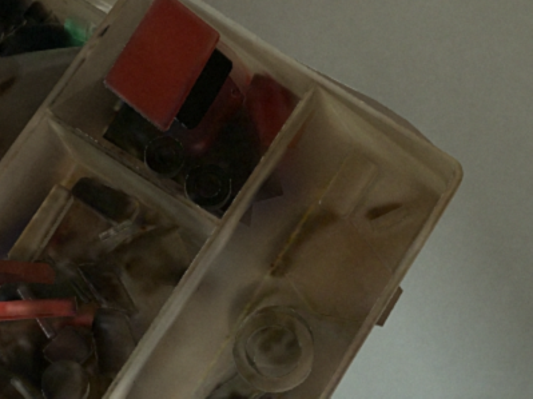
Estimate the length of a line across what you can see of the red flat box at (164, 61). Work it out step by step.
Physical size: about 3.1 cm
Opposite edges: (129, 39), (196, 81)
Size in the image = sqrt((196 - 129)^2 + (81 - 39)^2) = 79 px
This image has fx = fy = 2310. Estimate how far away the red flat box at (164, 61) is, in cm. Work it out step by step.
Distance = focal length * physical size / size in the image = 2310 * 3.1 / 79 = 90.6 cm
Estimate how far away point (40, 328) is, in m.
0.88
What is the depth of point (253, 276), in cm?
89.7
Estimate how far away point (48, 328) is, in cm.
87.8
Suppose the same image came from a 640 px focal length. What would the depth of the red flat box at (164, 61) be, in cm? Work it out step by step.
Distance = focal length * physical size / size in the image = 640 * 3.1 / 79 = 25.1 cm
